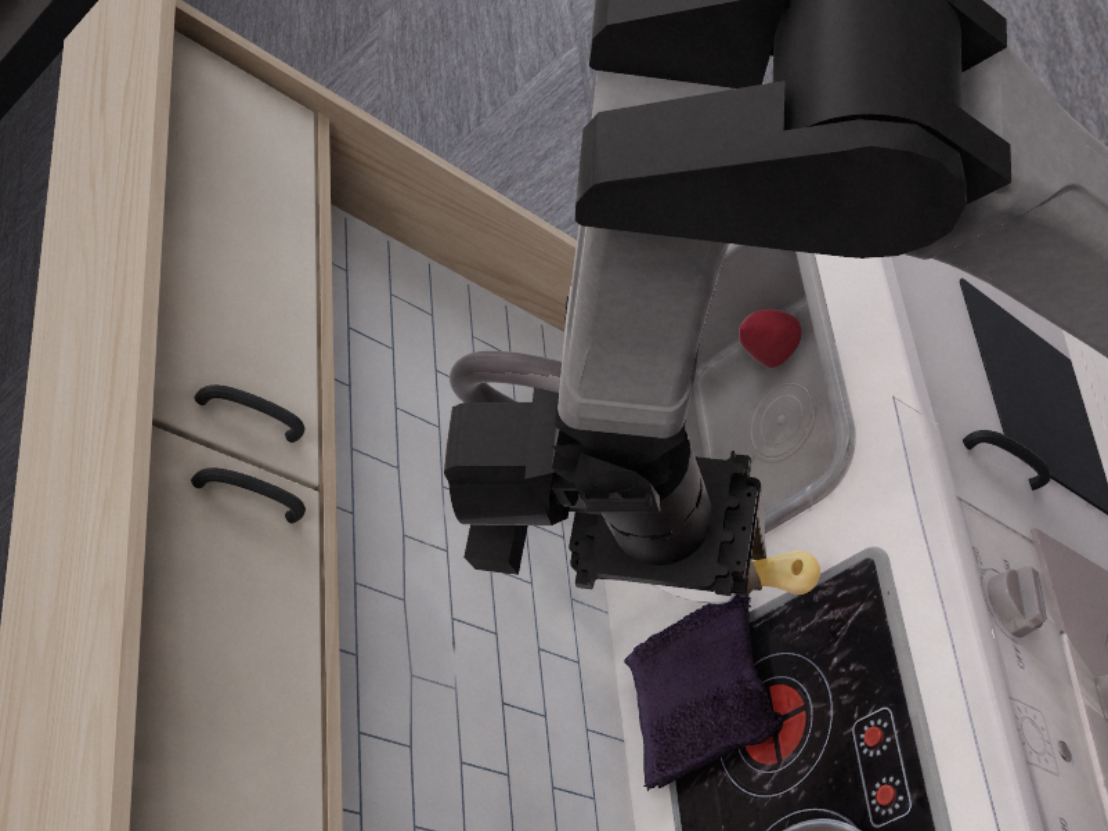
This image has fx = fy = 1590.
distance from the knife at x=797, y=577 to the dark red toy at x=769, y=336? Reply in plain English.
roughly 27.6 centimeters
Can you estimate how wide the dark red toy at x=769, y=336 actually is? Reply in plain English.
Somewhere near 4.3 centimeters.
In terms of depth, which comes first from the camera: the knife at x=797, y=577 or the dark red toy at x=769, y=336? Reply in plain English.
The knife is nearer.
